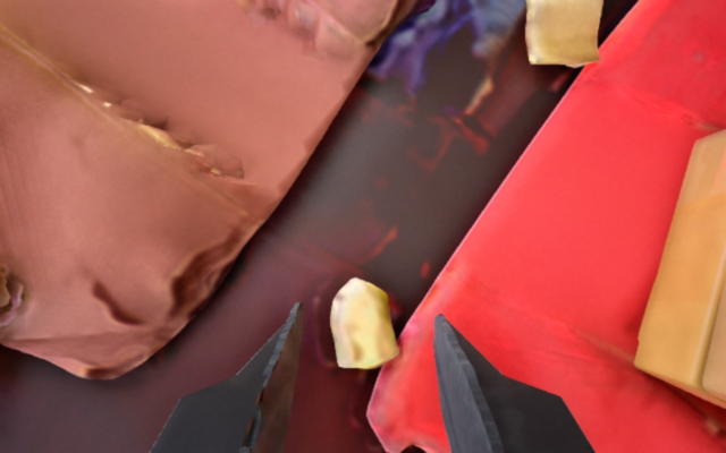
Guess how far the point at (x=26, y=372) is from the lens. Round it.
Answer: Somewhere near 10cm.
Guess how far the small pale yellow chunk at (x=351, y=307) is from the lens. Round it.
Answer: Somewhere near 10cm.
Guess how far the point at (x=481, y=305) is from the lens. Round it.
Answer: Somewhere near 10cm.
